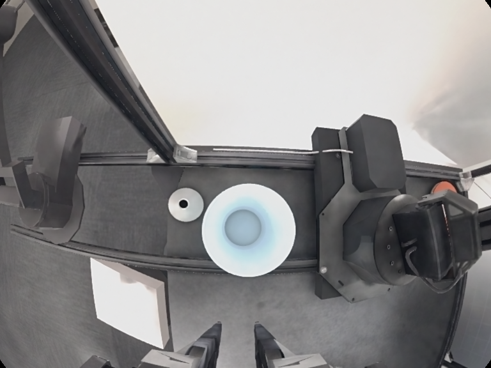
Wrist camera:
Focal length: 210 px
The remaining forward travel before the fingers are even with the white funnel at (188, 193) is 161 millimeters.
Of the cup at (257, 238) and the point at (72, 183), the one closer to the gripper's fingertips is the cup.
Measured at the fingertips, my distance to the point at (297, 207) is 224 millimeters.
Projected onto the approach axis, the distance from the fingertips to the point at (142, 159) comes to 154 millimeters.
Aiming the tool tip at the white funnel without moving forward requires 80 millimeters to the left and 112 millimeters up.
For the fingers to line up with the point at (142, 159), the hand should shift 159 millimeters to the left.
